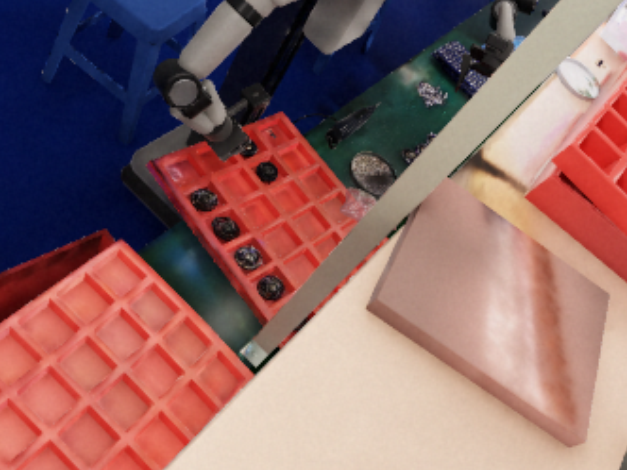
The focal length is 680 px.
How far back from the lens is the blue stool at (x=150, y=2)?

197.0 centimetres

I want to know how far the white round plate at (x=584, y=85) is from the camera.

123.1 centimetres

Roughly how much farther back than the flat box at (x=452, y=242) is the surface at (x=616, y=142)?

20.8 centimetres

